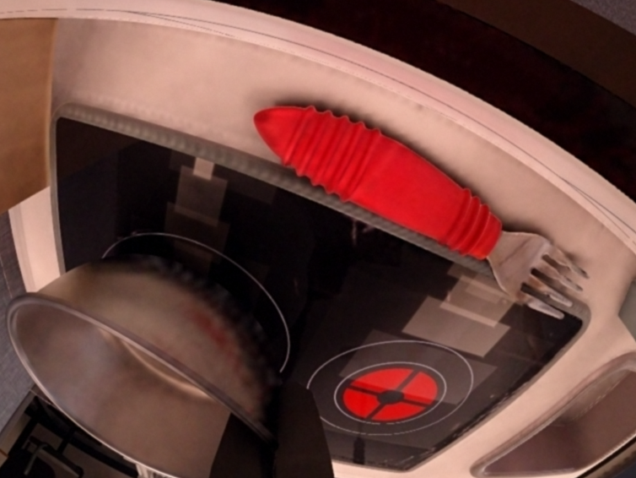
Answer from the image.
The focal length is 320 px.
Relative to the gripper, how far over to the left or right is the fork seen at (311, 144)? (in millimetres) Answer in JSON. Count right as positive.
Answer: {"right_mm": 10}
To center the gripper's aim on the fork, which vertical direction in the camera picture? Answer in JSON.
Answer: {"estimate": "up"}
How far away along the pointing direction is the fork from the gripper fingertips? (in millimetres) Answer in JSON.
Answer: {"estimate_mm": 27}
